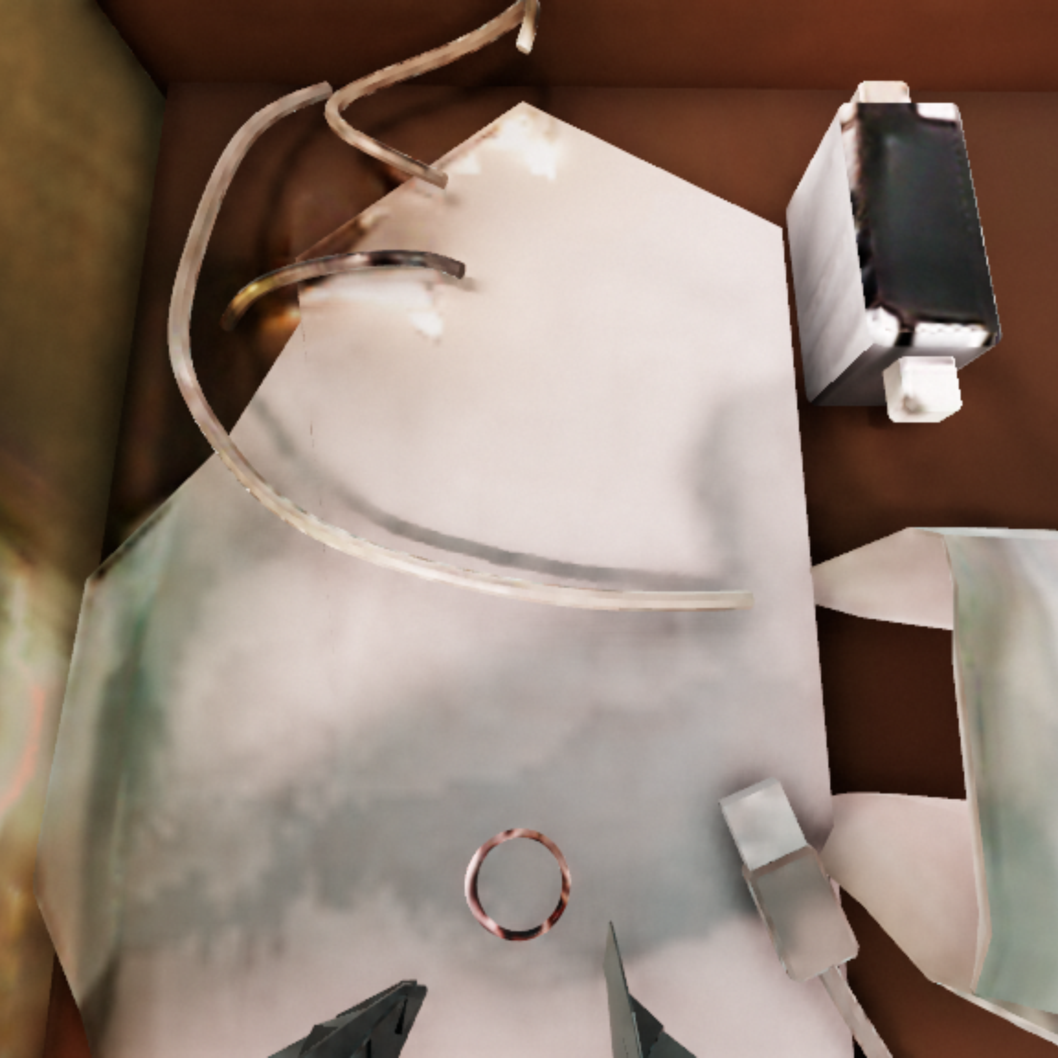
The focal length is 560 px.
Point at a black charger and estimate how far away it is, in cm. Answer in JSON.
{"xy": [886, 309], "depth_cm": 11.3}
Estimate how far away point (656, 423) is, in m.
0.131
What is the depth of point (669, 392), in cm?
13.3
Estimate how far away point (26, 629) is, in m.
0.112
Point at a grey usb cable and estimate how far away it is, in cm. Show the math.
Position in the image: (799, 946)
Edge pixels: (771, 943), (843, 912)
Span in the image = √((843 - 771)² + (943 - 912)²) = 78 px
Real span ≈ 1.4 cm
Depth = focal length × real span / span in the image = 560 × 1.4 / 78 = 10.1 cm
